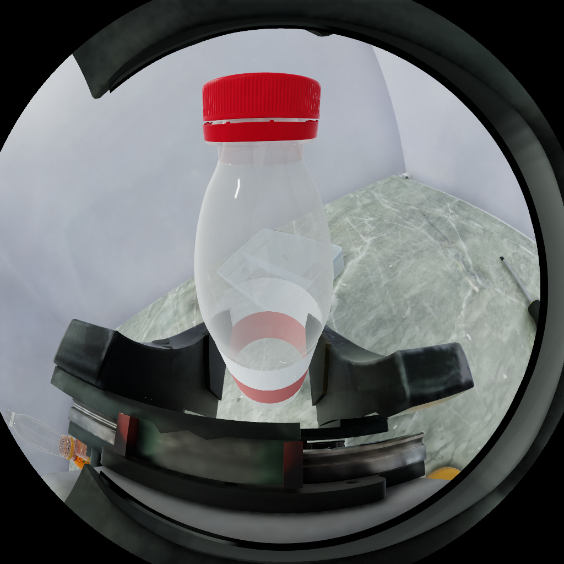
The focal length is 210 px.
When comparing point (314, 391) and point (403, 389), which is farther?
point (314, 391)

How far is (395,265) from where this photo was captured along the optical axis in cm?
28.7

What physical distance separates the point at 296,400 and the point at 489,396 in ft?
0.704

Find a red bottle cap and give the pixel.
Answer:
(251, 101)

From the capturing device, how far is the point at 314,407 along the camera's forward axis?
19.8 centimetres

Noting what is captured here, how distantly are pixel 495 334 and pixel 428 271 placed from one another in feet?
0.436

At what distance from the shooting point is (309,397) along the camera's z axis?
0.209 meters

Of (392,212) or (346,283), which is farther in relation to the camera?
(392,212)

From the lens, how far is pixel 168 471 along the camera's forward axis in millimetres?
22

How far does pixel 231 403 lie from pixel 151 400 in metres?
0.226

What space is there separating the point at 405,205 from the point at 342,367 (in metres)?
0.430

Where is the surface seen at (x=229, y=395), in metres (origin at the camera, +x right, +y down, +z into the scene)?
(-0.067, 0.146, 0.245)

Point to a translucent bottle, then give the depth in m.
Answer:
[266,341], 0.075 m

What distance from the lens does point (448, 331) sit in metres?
0.189

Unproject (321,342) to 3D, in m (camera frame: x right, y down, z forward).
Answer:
(0.019, 0.029, 0.098)

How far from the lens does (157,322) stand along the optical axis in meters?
0.429

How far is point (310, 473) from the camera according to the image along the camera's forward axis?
0.086 feet

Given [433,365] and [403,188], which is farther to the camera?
[403,188]

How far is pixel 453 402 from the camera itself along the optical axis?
13.8 cm
